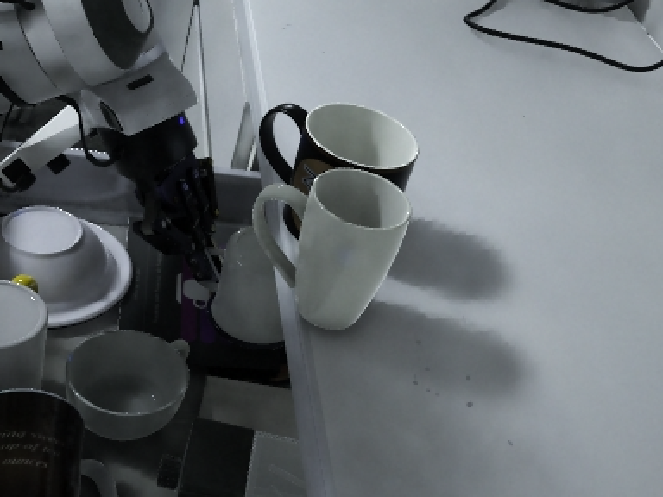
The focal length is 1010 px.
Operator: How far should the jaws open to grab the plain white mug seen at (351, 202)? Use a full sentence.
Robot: The true width of the plain white mug seen at (351, 202) is 10.3 cm.
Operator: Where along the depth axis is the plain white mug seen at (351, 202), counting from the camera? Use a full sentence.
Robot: The plain white mug seen at (351, 202) lies at roughly 72.6 cm from the camera.
